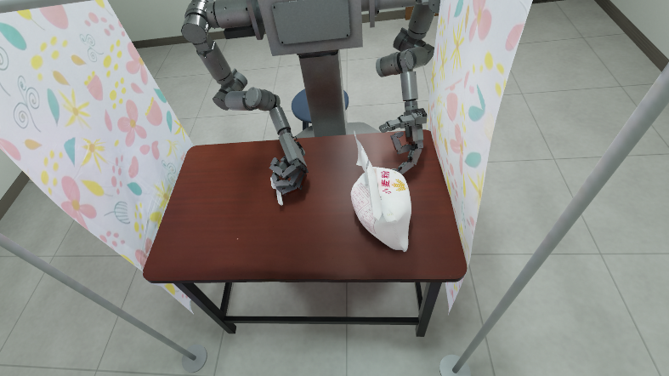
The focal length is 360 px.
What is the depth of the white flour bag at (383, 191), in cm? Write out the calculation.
Real size ≈ 16.8 cm
Edge pixels: (351, 190), (409, 192)
Size in pixels = sqrt((409 - 351)^2 + (192 - 190)^2) = 58 px
Distance = focal length * real size / size in pixels = 360 * 16.8 / 58 = 104.3 cm
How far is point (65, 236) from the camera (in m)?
2.284
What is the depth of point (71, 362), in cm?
176.1
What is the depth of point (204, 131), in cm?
273.5
